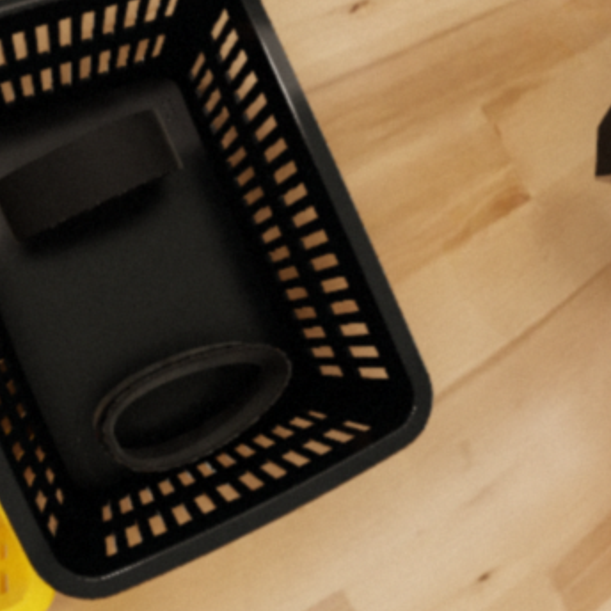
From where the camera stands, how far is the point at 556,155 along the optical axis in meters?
0.28

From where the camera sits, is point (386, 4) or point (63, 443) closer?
point (63, 443)

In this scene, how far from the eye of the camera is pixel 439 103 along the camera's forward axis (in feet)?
0.86

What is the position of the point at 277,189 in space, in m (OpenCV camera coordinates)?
(-0.008, -0.035, 0.201)

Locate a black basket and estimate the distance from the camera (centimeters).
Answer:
(146, 260), 22.0 centimeters

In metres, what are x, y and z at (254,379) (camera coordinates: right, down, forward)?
(-0.017, 0.025, 0.229)

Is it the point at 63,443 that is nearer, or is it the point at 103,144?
the point at 103,144

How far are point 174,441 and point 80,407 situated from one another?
1.25 inches

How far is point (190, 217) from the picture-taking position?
22.6 centimetres

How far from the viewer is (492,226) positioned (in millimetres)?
265

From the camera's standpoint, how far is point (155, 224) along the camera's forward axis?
0.22 metres

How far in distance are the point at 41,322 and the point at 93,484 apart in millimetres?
54

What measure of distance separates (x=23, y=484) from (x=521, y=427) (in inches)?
7.42

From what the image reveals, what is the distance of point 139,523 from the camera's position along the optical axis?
0.18 m

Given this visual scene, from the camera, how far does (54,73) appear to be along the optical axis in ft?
0.64

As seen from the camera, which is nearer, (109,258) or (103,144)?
(103,144)

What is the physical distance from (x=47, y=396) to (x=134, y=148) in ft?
0.28

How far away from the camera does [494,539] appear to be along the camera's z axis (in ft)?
0.84
